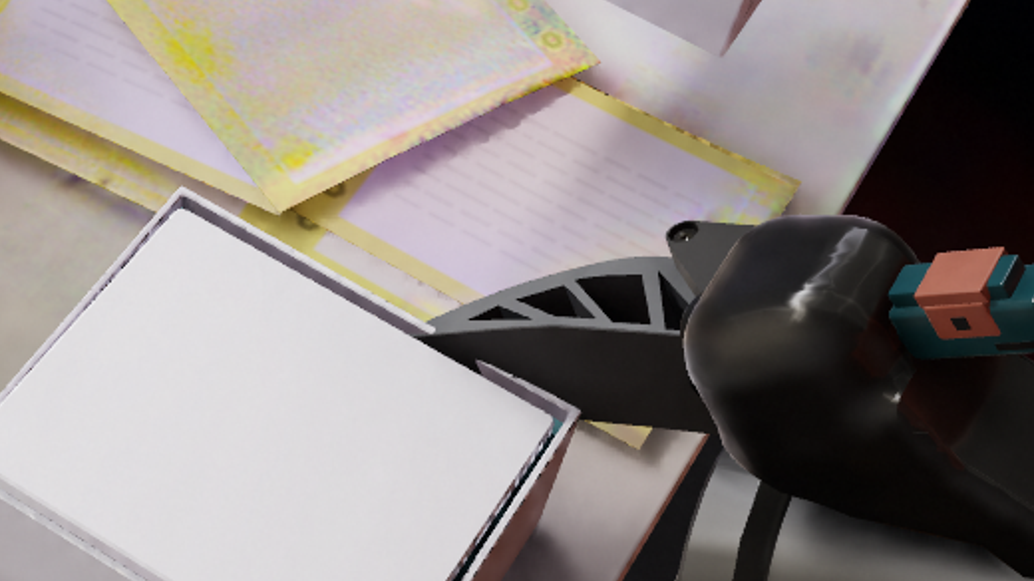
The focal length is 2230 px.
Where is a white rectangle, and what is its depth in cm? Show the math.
Location: (201, 379)
Opposite edges: (71, 325), (461, 567)
Size in pixels = sqrt((461 - 71)^2 + (567 - 325)^2) = 459 px
Actual size ≈ 9.1 cm
Depth = focal length * actual size / size in pixels = 2230 * 9.1 / 459 = 44.2 cm
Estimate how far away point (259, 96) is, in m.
0.538
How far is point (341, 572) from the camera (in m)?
0.418
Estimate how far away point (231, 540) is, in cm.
41.9
